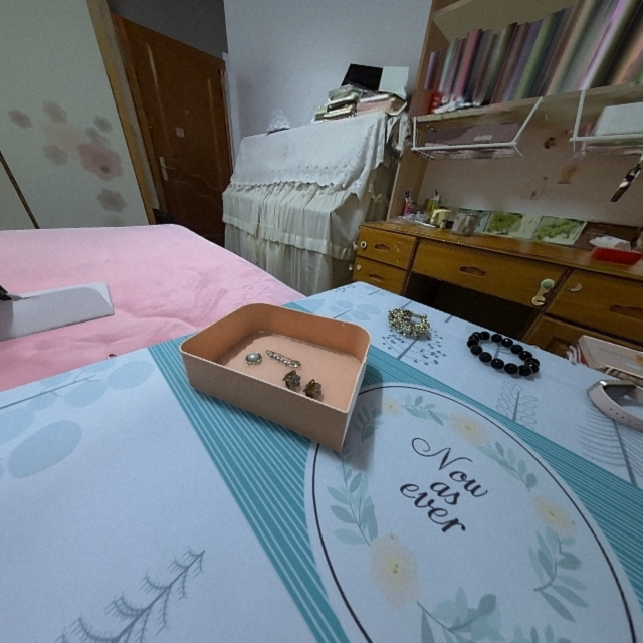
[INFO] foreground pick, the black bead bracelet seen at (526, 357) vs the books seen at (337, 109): The black bead bracelet
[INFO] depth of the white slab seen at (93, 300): 21.6in
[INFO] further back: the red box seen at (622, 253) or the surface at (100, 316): The red box seen at (622, 253)
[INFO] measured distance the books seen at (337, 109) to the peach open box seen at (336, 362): 65.2in
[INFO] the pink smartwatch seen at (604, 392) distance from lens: 9.7in
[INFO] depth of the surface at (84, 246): 41.9in
